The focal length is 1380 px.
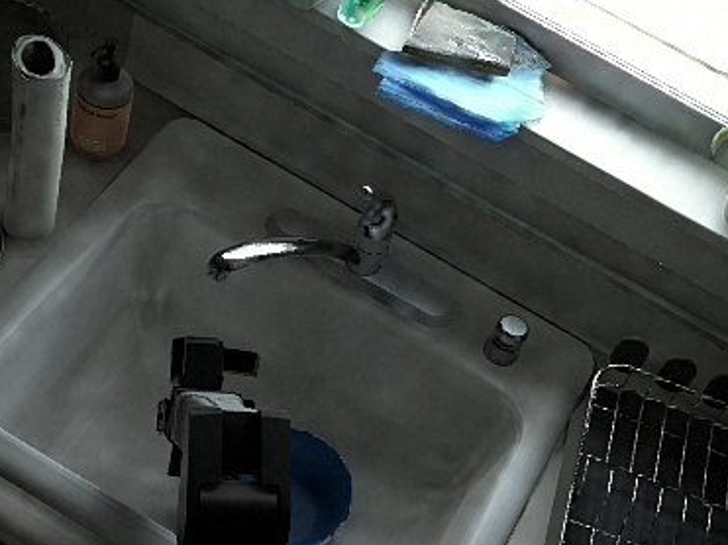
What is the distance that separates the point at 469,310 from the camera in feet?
5.68

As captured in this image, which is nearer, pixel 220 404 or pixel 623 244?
pixel 220 404

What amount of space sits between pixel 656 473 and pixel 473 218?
1.273 ft

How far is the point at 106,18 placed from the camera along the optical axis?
1.81m

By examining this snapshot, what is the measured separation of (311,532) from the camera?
1.70 m

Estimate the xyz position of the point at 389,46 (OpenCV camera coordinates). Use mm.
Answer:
(30, -264, 1609)

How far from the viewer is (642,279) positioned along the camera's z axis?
1.70 metres

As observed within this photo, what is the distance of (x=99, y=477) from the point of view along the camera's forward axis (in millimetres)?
1693

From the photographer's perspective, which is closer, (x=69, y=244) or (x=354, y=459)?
(x=69, y=244)

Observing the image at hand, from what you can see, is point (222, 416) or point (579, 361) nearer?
point (222, 416)

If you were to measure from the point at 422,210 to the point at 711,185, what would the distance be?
372mm

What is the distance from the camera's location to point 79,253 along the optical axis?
1.63 metres

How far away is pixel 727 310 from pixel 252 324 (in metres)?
0.60

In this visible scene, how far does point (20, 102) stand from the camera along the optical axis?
4.770 feet

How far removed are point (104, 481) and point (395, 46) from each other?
62.8 centimetres

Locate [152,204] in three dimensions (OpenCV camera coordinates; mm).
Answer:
(-259, -83, 1707)

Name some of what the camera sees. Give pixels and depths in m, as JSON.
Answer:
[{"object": "sink fixture", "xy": [397, 287], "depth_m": 1.707}, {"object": "white paper towel roll", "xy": [34, 218], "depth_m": 1.603}]

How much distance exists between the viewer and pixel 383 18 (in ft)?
5.36
